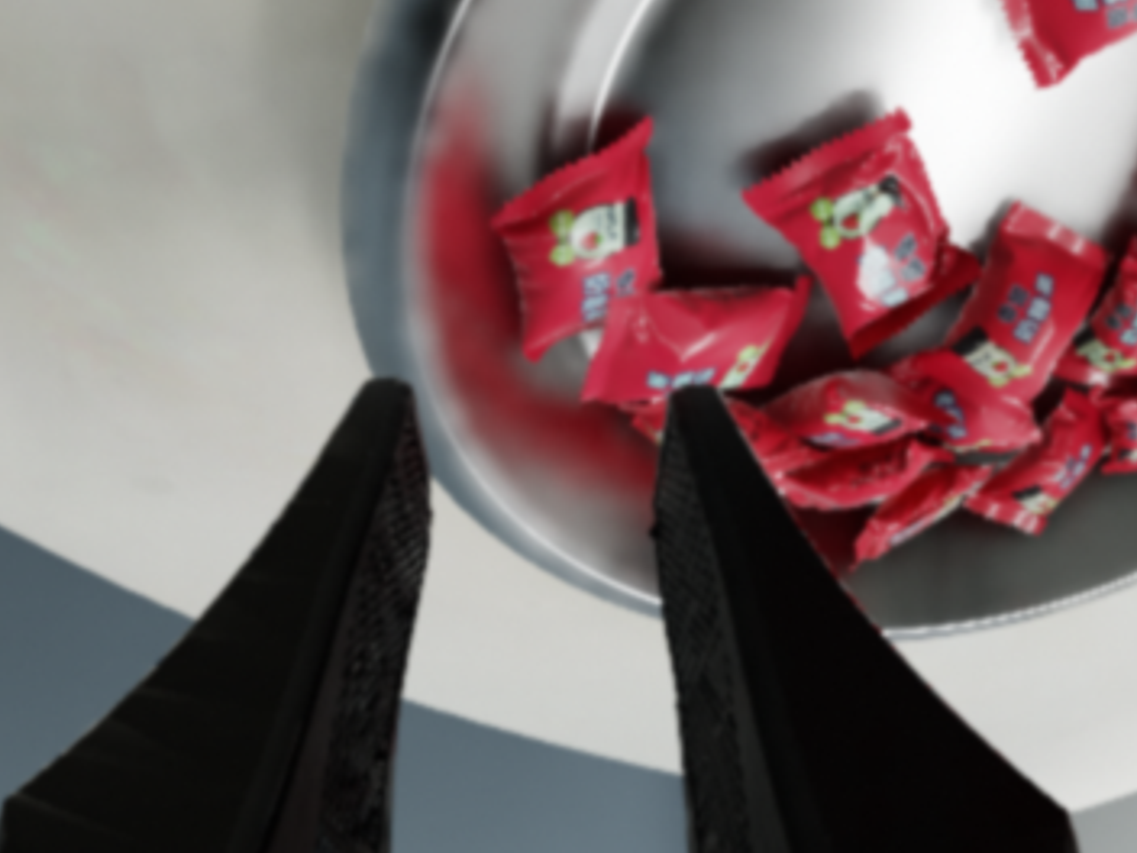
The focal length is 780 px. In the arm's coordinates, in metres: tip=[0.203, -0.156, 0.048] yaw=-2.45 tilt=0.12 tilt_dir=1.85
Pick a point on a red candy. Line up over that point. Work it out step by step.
Red candy: at (608, 243)
Going straight down, the gripper lands at: (551, 283)
Offset right in the image: about 0.009 m
Offset up in the image: about 0.007 m
Image right, in the arm's axes = (cos(yaw), sin(yaw)) = (cos(-2.45), sin(-2.45)) = (-0.770, -0.638)
Image up, in the arm's axes = (-sin(yaw), cos(yaw)) = (0.638, -0.770)
Move = offset right * image right + offset up * image up = 0.009 * (-0.770, -0.638) + 0.007 * (0.638, -0.770) = (-0.002, -0.011) m
Goal = tip + move = (0.203, -0.156) + (-0.002, -0.011) = (0.201, -0.167) m
Length of the move = sqrt((-0.002)^2 + (-0.011)^2) = 0.011 m
Lined up to begin with (within 0.02 m)? 0.011 < 0.02, so yes
